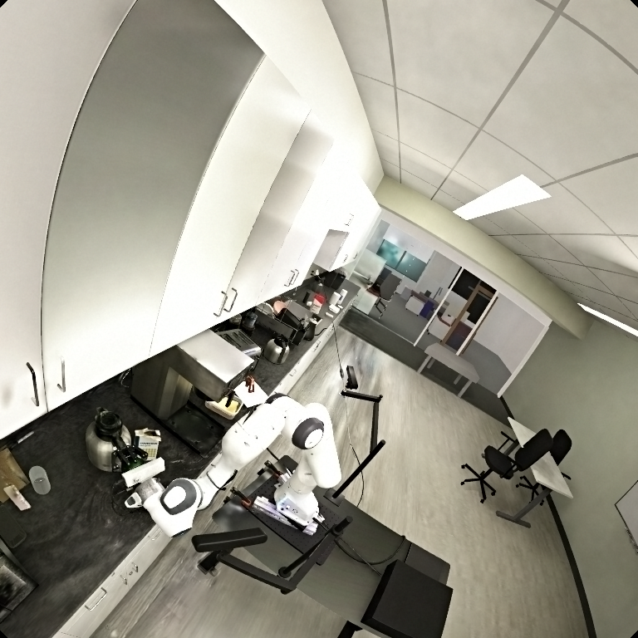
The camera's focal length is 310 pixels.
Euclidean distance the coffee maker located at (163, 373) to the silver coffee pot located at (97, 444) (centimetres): 40.4
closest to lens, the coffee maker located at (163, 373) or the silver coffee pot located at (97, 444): silver coffee pot
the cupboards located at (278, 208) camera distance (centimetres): 121.6
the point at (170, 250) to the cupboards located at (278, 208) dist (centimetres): 60.1
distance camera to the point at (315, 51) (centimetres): 115.6
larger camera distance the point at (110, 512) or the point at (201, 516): point at (201, 516)
